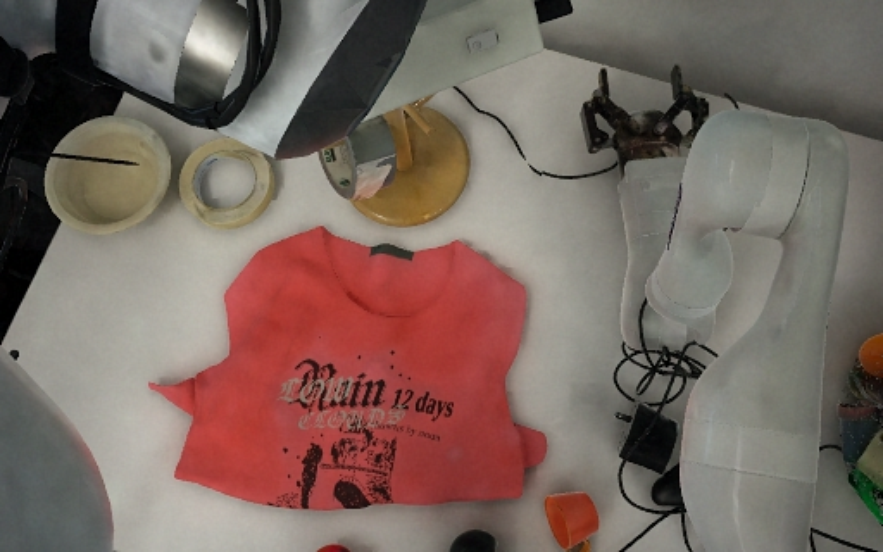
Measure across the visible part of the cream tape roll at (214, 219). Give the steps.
True size ≈ 12.0 cm
Edge pixels: (195, 151), (259, 215)
Apparent size = √((259 − 195)² + (215 − 151)²) = 91 px
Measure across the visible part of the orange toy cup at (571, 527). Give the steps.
True size ≈ 5.5 cm
Edge pixels: (571, 493), (571, 546)
Apparent size = 546 − 493 = 53 px
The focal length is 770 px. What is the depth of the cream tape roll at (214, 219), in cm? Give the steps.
Depth = focal length × true size / apparent size = 770 × 12.0 / 91 = 101.5 cm
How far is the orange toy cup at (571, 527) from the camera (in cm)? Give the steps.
Depth = focal length × true size / apparent size = 770 × 5.5 / 53 = 79.9 cm
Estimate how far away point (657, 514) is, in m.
0.868
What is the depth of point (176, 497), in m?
0.896
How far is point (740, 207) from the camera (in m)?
0.573
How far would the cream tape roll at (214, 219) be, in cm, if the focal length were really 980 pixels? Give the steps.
Depth = focal length × true size / apparent size = 980 × 12.0 / 91 = 129.2 cm
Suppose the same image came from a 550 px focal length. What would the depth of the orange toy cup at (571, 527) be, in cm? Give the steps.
Depth = focal length × true size / apparent size = 550 × 5.5 / 53 = 57.1 cm
